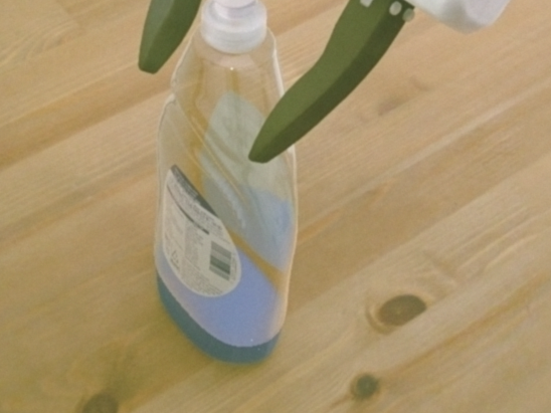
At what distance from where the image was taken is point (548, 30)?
89.5cm

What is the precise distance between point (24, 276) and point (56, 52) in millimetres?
198

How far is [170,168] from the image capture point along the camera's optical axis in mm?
623

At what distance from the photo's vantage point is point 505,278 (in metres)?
0.745

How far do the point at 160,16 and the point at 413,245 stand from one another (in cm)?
25.3

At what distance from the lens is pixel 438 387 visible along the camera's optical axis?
0.692 meters

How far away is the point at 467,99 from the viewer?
2.766 ft

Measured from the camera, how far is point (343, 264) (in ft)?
2.441

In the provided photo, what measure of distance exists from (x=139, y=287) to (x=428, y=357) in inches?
7.03

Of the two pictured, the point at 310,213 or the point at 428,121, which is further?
the point at 428,121

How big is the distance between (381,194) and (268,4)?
0.198 metres

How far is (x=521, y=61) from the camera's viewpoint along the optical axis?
0.872 meters

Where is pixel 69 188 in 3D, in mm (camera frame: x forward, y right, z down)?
(770, -134, -12)

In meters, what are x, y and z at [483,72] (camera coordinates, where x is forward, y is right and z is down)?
(0.862, 0.151, -0.097)

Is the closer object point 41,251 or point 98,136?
point 41,251

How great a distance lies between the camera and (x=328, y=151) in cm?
80.4

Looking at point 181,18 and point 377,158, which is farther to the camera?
point 377,158
